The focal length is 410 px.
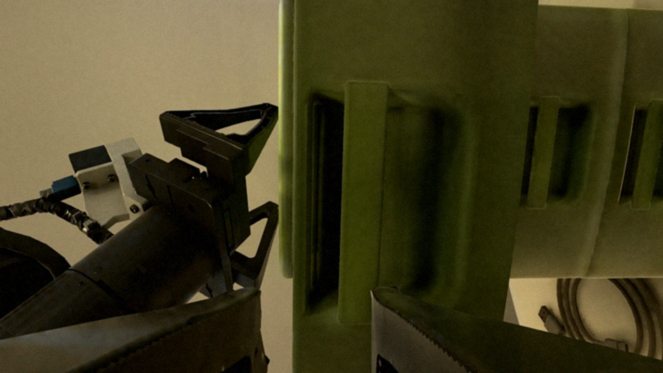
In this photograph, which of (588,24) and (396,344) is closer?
(396,344)

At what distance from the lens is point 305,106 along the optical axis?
0.318 feet

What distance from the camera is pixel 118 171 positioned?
0.897 ft

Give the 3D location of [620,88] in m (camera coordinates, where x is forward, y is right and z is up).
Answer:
(0.226, 0.158, 0.054)

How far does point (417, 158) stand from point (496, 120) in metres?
0.023

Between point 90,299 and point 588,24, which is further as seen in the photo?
point 588,24

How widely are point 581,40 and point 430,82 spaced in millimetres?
174

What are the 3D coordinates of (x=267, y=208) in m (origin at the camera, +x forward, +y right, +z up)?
(0.351, -0.054, -0.018)

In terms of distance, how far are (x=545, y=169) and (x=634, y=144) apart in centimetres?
6.4

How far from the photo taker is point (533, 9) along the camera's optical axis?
3.87 inches

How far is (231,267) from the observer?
1.006 ft

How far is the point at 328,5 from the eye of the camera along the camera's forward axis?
0.309 feet

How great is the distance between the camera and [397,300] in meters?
0.063

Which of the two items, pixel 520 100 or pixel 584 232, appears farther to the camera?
pixel 584 232

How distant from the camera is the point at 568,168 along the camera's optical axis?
245 millimetres

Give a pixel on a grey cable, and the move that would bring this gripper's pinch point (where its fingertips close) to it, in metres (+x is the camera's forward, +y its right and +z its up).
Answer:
(606,341), offset (0.232, 0.209, -0.091)

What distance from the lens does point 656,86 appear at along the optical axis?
0.227 metres

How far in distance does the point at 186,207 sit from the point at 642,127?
0.268m
